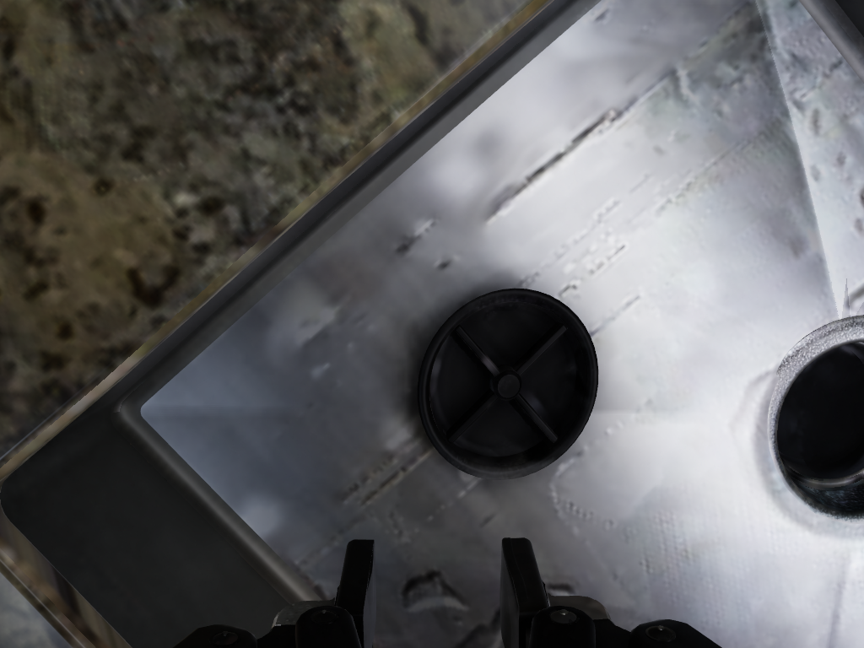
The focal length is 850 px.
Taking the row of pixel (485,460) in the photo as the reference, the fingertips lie below it.
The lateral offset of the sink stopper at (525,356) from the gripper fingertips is 4.2 centimeters to the right.
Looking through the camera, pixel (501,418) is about 41.2 centimeters away.
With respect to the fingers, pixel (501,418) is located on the right.
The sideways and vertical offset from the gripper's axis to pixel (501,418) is 3.2 centimeters to the right and 1.9 centimeters down.
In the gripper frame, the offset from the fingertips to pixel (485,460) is 2.4 centimeters to the right, 3.7 centimeters down and 19.0 centimeters forward.
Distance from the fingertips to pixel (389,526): 21.6 centimeters.
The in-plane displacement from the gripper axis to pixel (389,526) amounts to 2.3 centimeters to the left and 7.6 centimeters down.
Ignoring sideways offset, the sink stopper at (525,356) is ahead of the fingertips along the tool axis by 19.5 centimeters.
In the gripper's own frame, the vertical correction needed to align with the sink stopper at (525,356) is 1.3 centimeters up.
